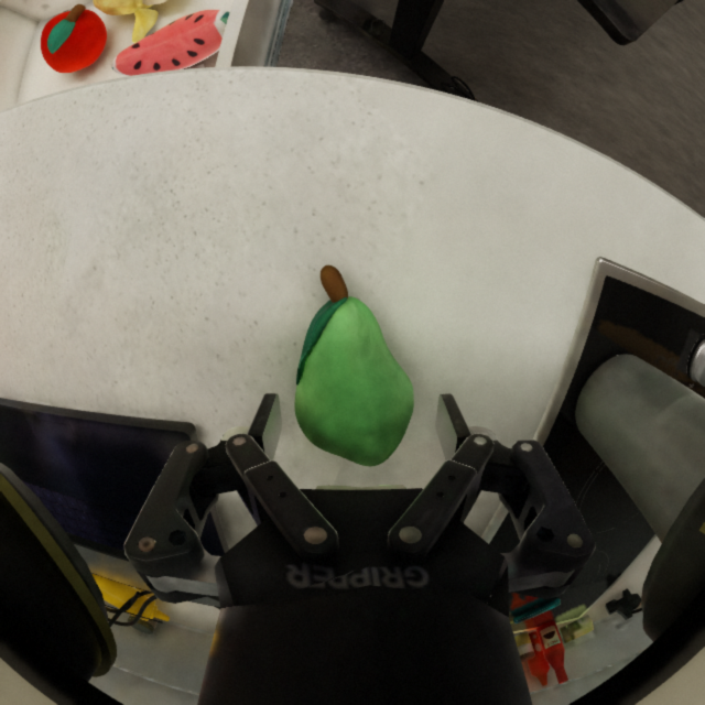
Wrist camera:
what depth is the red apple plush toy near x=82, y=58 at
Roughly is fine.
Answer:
21 centimetres
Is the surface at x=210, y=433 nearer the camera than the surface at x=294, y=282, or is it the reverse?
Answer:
the surface at x=294, y=282
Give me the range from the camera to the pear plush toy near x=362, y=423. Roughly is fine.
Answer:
15 centimetres
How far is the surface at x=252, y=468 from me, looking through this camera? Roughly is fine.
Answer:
11 centimetres
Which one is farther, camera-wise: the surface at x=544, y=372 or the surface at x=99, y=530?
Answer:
the surface at x=99, y=530
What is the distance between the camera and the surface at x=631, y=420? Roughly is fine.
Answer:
16 centimetres
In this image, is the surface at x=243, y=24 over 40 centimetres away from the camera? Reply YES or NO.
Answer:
NO
